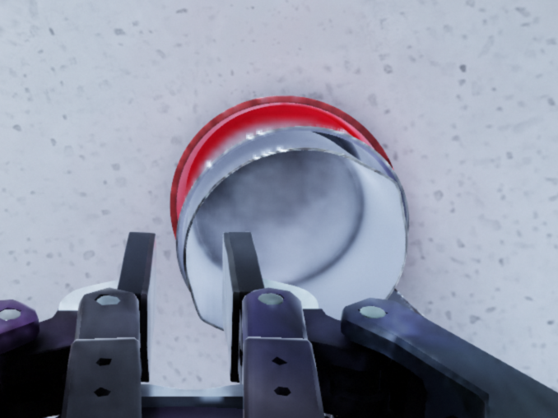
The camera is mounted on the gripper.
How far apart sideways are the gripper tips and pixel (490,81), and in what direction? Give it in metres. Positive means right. 0.089
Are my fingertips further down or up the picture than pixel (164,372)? up
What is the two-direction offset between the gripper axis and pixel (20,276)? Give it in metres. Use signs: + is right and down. [-0.061, 0.042]
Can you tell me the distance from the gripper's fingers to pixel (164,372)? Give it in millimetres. 89
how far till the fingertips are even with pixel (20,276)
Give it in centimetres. 8.4
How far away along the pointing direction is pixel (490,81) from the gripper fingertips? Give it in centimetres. 4.6
